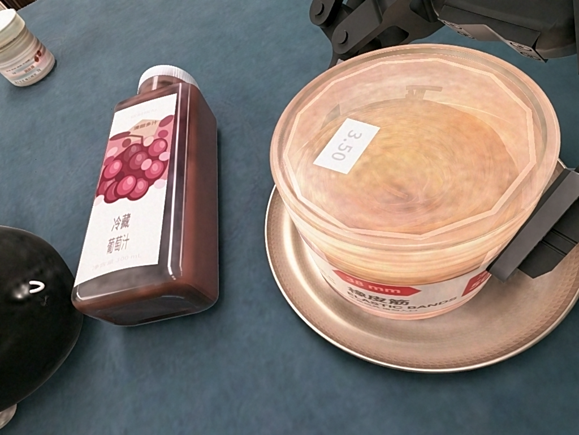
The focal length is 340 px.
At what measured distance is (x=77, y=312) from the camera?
0.176 meters

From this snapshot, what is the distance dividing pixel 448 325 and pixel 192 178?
135 millimetres

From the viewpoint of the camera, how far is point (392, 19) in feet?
0.407

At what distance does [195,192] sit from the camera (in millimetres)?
172

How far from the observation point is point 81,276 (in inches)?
6.01

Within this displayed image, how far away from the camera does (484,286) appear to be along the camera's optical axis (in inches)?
5.76

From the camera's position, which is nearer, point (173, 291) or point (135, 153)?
point (173, 291)

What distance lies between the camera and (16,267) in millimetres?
147

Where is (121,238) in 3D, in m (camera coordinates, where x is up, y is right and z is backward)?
(-0.009, -0.077, -0.158)

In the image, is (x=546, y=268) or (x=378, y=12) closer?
(x=546, y=268)

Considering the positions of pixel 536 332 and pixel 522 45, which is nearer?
pixel 522 45

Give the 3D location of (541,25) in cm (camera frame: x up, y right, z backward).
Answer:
(5.1, 6.8, -9.3)

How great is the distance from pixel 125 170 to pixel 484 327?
0.183 m

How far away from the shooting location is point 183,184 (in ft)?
0.553

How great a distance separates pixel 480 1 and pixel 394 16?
2.9cm

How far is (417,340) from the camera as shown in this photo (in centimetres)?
14.1

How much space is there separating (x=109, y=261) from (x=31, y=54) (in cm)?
30.3
